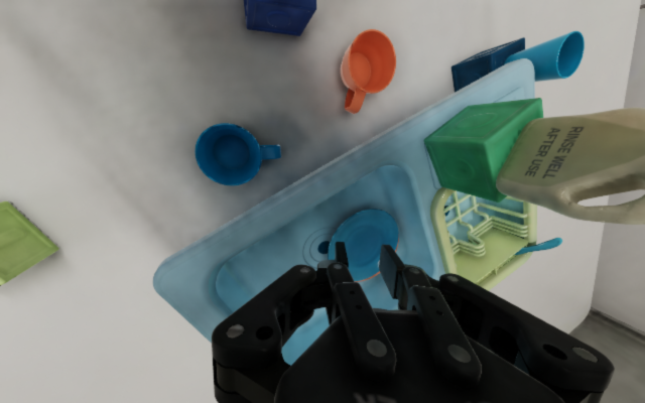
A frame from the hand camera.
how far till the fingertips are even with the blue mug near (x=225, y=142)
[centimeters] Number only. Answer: 7.3
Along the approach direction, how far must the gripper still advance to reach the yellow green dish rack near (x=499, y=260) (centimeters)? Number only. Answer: 10.8
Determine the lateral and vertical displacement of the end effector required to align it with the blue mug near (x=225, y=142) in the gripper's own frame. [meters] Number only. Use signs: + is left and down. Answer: 0.133, -0.088
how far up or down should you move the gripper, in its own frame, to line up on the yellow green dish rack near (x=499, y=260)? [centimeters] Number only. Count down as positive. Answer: 6.0
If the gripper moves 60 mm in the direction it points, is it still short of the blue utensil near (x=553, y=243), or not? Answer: yes
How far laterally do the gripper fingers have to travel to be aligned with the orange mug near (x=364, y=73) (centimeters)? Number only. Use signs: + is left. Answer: -1.6
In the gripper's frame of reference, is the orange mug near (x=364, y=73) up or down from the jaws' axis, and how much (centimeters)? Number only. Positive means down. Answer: -16.9
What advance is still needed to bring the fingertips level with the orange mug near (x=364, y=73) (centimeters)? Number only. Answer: 12.3
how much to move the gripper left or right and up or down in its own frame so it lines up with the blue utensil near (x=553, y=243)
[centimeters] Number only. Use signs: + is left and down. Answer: -26.2, 3.5
